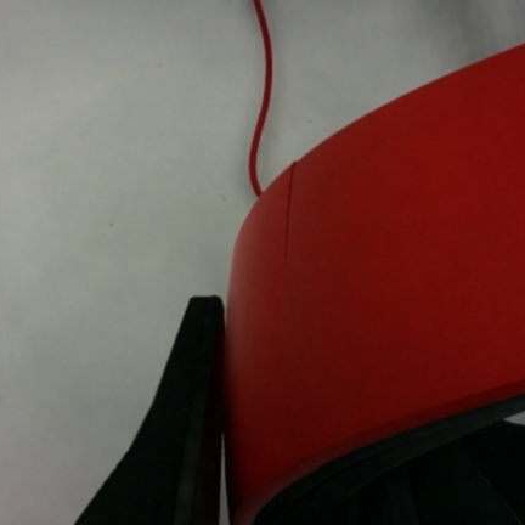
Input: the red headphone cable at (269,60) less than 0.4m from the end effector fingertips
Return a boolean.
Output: true
